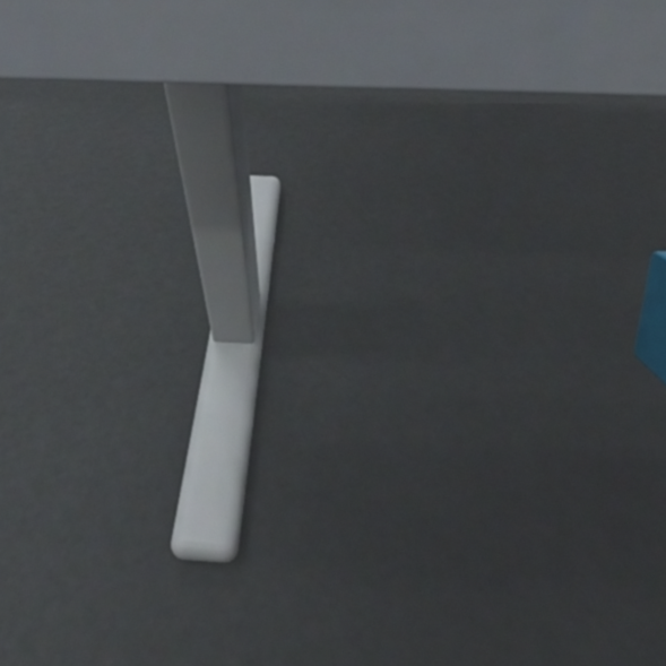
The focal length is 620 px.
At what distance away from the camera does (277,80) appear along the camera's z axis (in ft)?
0.338

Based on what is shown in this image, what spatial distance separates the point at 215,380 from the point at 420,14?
0.724 meters

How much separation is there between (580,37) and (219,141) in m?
0.492

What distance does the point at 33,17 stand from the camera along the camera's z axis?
0.093 meters

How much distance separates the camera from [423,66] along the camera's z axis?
0.100 m

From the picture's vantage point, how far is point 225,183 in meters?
0.591

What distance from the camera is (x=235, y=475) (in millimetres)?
725

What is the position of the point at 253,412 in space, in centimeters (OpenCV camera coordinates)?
(-10.0, 9.4, 78.4)

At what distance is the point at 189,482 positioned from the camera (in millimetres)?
718

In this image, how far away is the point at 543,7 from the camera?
9.2 cm

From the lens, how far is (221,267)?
696 millimetres

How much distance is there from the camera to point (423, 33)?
0.313ft

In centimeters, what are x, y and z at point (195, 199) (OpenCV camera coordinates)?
(-14.0, -13.5, 61.0)

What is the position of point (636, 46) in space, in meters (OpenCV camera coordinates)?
(0.048, -0.046, 0.097)
